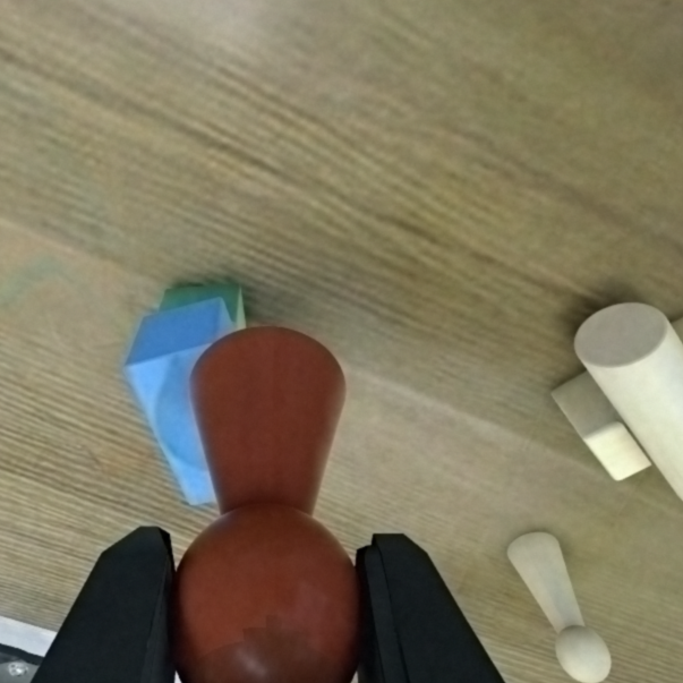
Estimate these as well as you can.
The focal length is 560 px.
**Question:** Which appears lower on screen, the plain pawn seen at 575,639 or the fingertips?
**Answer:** the plain pawn seen at 575,639

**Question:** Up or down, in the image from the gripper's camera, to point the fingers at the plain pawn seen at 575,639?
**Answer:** down

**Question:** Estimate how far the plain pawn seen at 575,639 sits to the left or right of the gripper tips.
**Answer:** right: 12.9 centimeters

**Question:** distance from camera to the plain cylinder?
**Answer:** approx. 18.1 centimeters

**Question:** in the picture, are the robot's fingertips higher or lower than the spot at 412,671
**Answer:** higher

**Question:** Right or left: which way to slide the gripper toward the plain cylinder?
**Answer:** right

